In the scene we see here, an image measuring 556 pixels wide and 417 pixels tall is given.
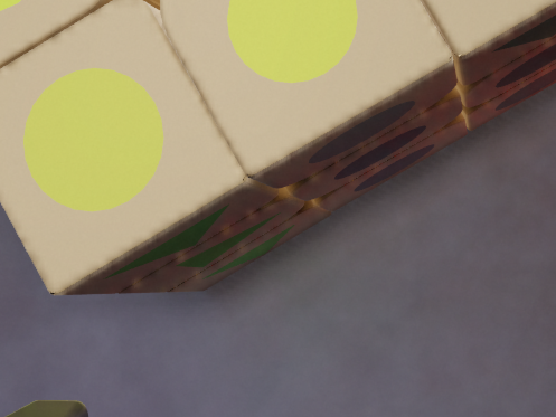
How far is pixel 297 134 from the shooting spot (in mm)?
168

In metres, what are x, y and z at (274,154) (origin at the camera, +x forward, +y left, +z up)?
(0.168, 0.000, 0.007)

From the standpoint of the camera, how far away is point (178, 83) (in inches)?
6.73

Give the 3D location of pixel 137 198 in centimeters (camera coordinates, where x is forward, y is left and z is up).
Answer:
(17.1, 1.8, 0.1)

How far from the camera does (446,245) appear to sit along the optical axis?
0.827 feet

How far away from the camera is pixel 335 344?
25.5 cm

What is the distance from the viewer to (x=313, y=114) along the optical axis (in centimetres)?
16.8

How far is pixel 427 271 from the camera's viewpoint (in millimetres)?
252

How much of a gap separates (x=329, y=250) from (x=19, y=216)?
93 millimetres

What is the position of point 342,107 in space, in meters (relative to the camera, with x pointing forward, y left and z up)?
(0.167, -0.008, 0.012)

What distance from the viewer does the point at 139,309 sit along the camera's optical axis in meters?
0.26

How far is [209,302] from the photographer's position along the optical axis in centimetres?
25.9

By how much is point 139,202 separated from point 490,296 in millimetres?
99

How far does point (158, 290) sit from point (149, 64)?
0.192ft

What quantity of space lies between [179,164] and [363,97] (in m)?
0.02

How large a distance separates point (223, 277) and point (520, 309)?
2.16 inches

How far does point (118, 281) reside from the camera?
189 mm

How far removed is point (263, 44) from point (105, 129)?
0.02 metres
